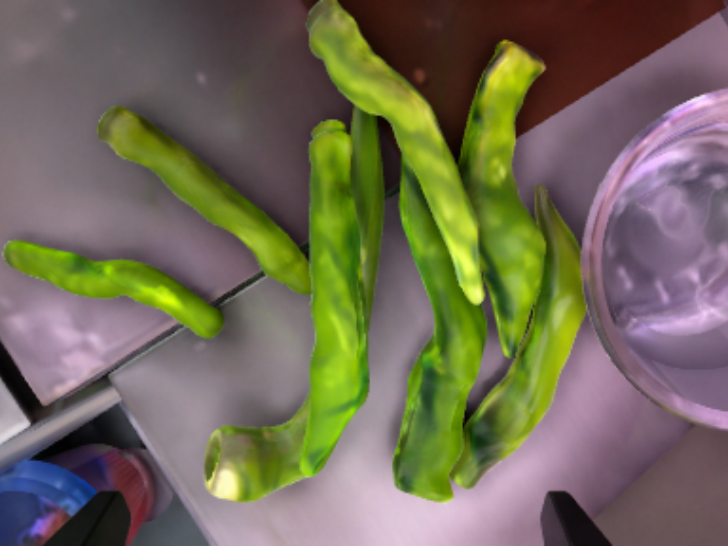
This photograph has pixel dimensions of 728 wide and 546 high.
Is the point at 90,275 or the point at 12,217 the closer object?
the point at 90,275

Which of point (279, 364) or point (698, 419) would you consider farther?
point (279, 364)

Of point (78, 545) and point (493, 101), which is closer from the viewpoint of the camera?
point (78, 545)

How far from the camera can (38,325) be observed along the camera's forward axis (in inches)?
14.29

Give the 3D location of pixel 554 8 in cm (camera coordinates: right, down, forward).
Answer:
(12.8, -17.8, 34.3)

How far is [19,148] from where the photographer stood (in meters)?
0.359

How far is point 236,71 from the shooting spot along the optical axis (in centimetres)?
35.2

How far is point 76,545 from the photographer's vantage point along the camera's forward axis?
94 mm

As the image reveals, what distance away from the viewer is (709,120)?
283 mm

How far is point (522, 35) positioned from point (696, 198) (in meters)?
0.161

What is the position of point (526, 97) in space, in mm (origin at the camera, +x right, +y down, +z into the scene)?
(110, -119, 346)

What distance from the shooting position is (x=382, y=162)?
350mm

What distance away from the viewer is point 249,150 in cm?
35.3

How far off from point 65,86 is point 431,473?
350 mm

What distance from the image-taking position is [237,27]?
35.1 centimetres

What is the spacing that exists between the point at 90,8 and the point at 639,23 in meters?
0.370

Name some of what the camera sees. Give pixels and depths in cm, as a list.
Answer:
- green pepper (332,382): 29.4 cm

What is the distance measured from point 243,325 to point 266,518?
0.449 feet
